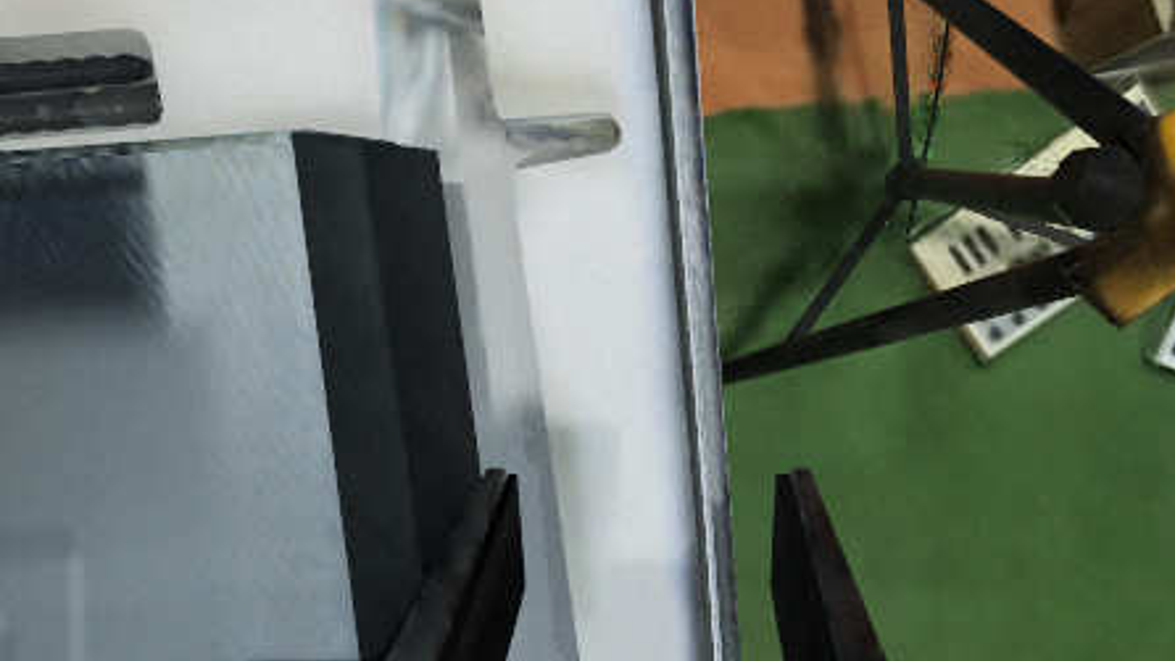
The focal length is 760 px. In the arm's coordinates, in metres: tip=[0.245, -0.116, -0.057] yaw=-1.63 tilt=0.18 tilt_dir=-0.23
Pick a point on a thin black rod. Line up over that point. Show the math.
Thin black rod: at (117, 72)
Where the gripper would land: (649, 475)
Error right in the image ≈ -0.127 m
Error up in the image ≈ 0.100 m
Image right, in the arm's axes = (cos(yaw), sin(yaw)) = (cos(-1.63), sin(-1.63)) = (-0.059, -0.998)
Image up, in the arm's axes = (-sin(yaw), cos(yaw)) = (0.998, -0.059)
Move = error right * image right + error up * image up = -0.127 * (-0.059, -0.998) + 0.100 * (0.998, -0.059) = (0.107, 0.121) m
New position = tip + move = (0.245, -0.116) + (0.107, 0.121) = (0.352, 0.005) m
Distance to move = sqrt(0.107^2 + 0.121^2) = 0.162 m
Lined up before the move (within 0.02 m)? 0.162 >= 0.02, so no
